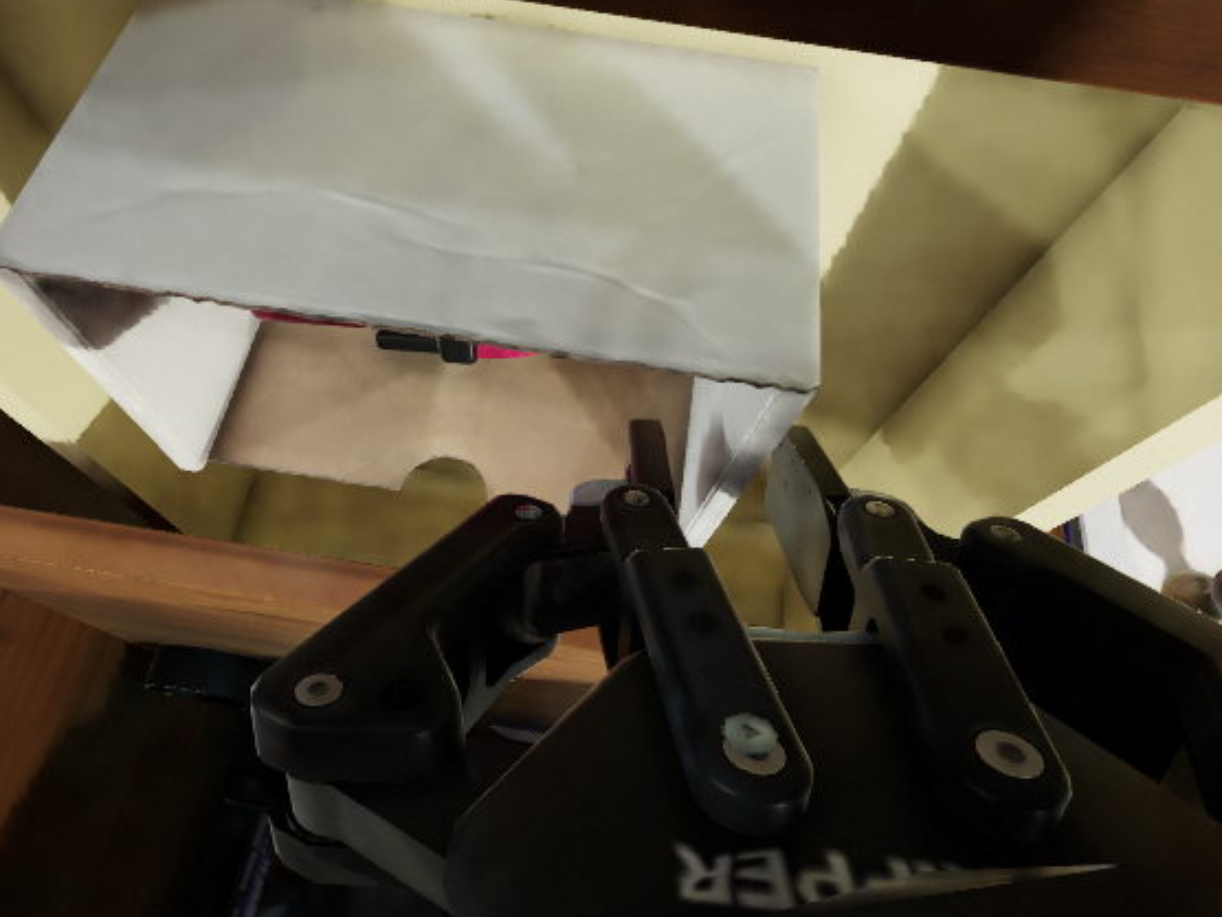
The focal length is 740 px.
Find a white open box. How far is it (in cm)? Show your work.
Location: (181, 192)
Endpoints: (18, 198), (819, 316)
Size in pixels = √((819 − 18)² + (316 − 198)²) = 810 px
Actual size ≈ 14.3 cm
Depth = focal length × actual size / size in pixels = 740 × 14.3 / 810 = 13.1 cm
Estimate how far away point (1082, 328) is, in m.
0.177
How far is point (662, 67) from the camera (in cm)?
15.6
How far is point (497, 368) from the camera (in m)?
0.217
